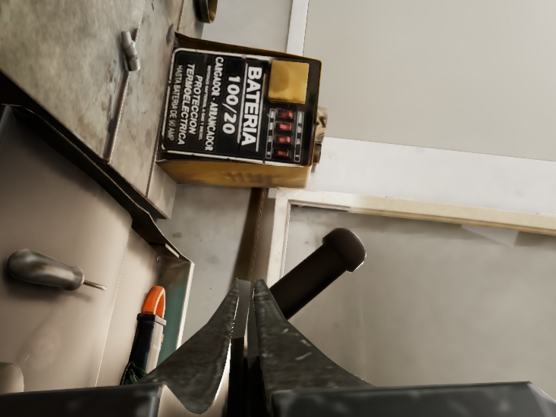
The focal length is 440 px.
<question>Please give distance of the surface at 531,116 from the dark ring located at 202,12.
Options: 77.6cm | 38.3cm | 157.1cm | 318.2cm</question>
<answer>77.6cm</answer>
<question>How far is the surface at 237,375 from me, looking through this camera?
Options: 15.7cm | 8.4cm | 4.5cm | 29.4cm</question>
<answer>8.4cm</answer>
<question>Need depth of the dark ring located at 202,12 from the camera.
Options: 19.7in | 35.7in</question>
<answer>35.7in</answer>
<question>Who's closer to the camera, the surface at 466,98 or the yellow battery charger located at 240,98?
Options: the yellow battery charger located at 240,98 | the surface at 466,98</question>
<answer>the yellow battery charger located at 240,98</answer>
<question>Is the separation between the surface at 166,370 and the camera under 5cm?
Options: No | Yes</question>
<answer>No</answer>
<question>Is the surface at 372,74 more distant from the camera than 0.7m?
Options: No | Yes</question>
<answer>Yes</answer>
